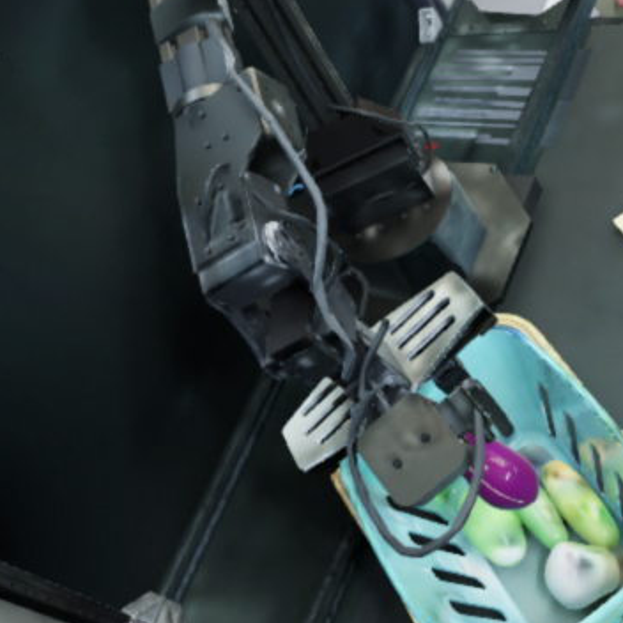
Range to the elongated toy food at (595, 530)? Use inches. Don't use digits.
Twenty-eight inches.
Checking: how far is the spot at pixel (195, 257) from my camera right now? Use inches. Don't use digits.
Twenty inches.
Depth check: which is nearer the camera, the rounded whitish toy at (574, 572) or the spot at pixel (404, 397)?
The spot at pixel (404, 397).
Please tell me the depth of the spot at pixel (165, 517) as seen from the camera. Use inches. Don't use digits.
Thirty-seven inches.
I want to know how far the spot at pixel (418, 581) is from the camera. Use inches. Don't use digits.
Twenty-seven inches.
Find the distance between the spot at pixel (197, 561) and the camera. Use inches. Don't use digits.
Thirty-six inches.
how far away is the elongated toy food at (595, 530) from the spot at pixel (418, 581)
Use inches. Don't use digits.
Six inches.
Is the spot at pixel (284, 622) at less than 16 inches from the camera? Write 1 for yes and 0 for no.
0
